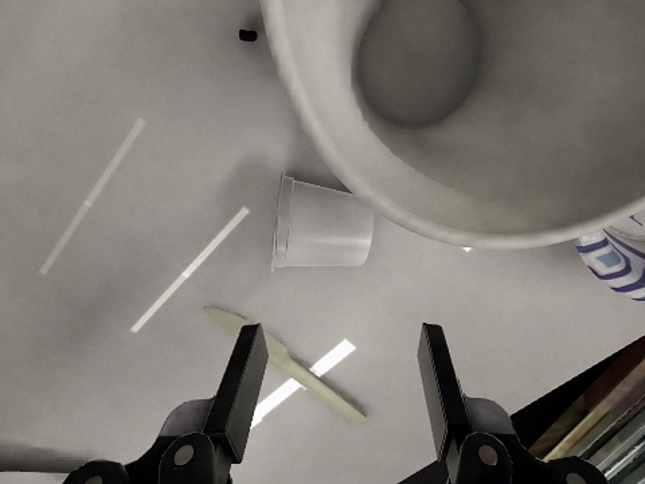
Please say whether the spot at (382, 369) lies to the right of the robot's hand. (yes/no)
yes
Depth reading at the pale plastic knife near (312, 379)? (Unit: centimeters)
about 22.8 cm
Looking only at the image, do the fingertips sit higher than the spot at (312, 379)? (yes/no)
yes
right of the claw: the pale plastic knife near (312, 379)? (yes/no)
no
